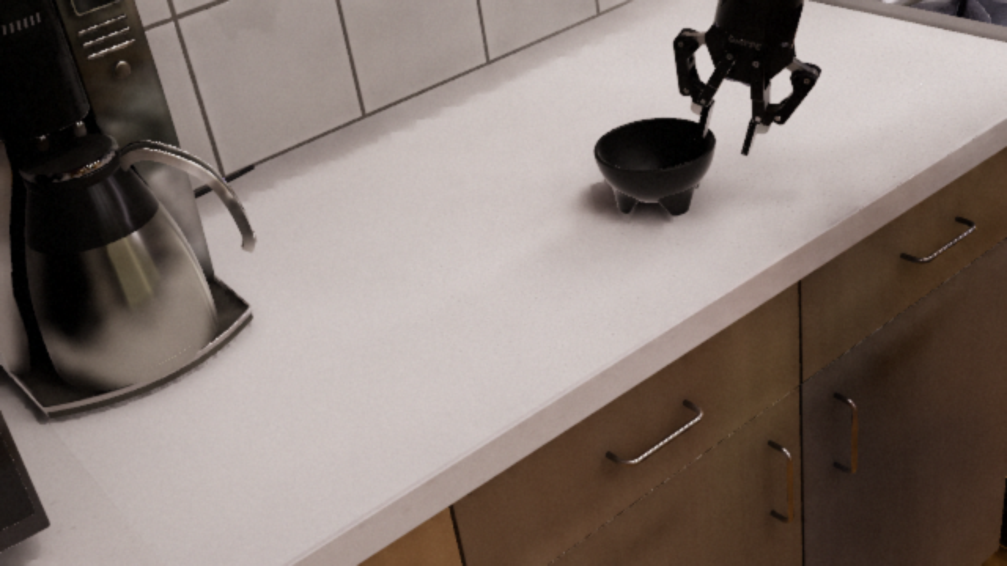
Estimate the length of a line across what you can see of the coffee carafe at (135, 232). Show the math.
True size ≈ 21.0 cm
Edges: (114, 138), (167, 373)
Size in the image = √((167 − 114)² + (373 − 138)²) = 241 px
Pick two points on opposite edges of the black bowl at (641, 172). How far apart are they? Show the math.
True size ≈ 11.1 cm
Edges: (596, 162), (709, 169)
Size in the image = √((709 − 596)² + (169 − 162)²) = 113 px
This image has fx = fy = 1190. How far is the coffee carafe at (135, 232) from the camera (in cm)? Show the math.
Distance from the camera = focal length × true size / size in the image = 1190 × 21.0 / 241 = 103.7 cm
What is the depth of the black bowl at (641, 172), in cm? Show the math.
Distance from the camera = focal length × true size / size in the image = 1190 × 11.1 / 113 = 116.9 cm
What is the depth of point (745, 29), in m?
1.054
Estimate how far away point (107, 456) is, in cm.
99.0
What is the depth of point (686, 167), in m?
1.145
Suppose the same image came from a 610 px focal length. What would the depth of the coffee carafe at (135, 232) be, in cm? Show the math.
Distance from the camera = focal length × true size / size in the image = 610 × 21.0 / 241 = 53.2 cm
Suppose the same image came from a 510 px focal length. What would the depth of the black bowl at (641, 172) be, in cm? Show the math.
Distance from the camera = focal length × true size / size in the image = 510 × 11.1 / 113 = 50.1 cm
